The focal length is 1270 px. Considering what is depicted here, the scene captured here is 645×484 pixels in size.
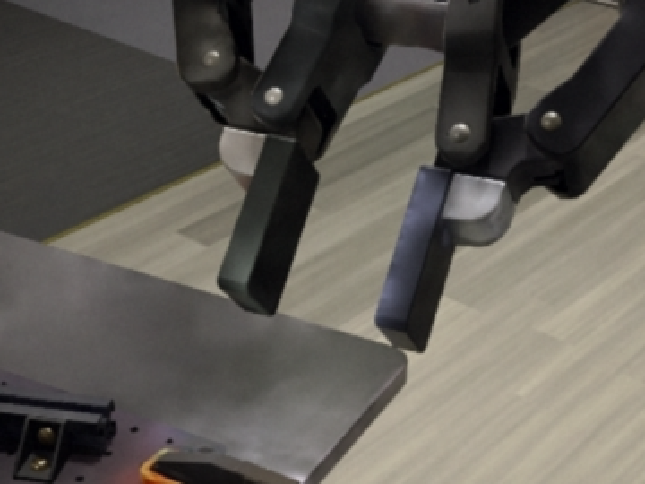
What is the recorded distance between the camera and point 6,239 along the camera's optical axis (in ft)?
3.314

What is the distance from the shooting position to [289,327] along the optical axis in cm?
89.0

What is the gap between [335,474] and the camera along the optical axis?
2.096m

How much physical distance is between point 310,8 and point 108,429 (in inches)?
20.27

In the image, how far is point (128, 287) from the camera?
942 millimetres

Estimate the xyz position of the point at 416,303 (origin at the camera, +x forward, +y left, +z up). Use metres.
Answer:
(0.266, -0.020, -0.013)

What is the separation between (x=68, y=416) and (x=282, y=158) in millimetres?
498

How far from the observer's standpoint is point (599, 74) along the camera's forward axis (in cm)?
26.6

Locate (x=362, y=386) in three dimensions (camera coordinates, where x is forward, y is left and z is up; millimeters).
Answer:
(827, -27, -94)

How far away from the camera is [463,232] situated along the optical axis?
275mm

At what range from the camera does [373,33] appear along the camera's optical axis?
0.304 meters

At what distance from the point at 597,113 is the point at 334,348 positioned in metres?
0.613

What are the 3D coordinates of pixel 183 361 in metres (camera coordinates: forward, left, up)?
(0.858, 0.092, -0.079)

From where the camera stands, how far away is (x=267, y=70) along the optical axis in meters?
0.289

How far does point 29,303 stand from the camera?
92.6 centimetres
